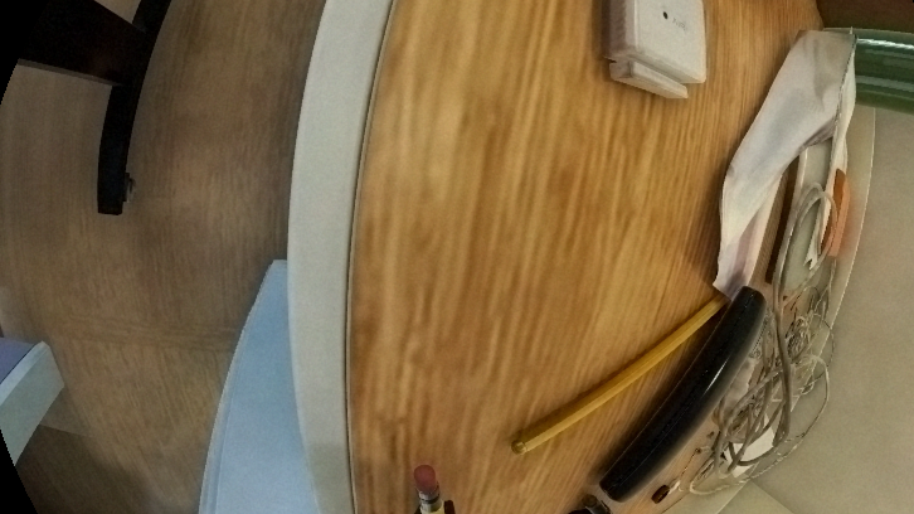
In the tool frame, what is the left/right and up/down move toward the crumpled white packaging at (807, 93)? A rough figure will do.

It's 0.22 meters to the right and 0.20 meters up in the gripper's frame.

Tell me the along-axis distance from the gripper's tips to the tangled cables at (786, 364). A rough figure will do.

0.07 meters in the pointing direction.

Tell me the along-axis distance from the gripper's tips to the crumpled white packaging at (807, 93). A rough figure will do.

0.02 meters in the pointing direction.

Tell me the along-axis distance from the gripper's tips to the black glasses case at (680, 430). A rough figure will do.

0.05 meters in the pointing direction.

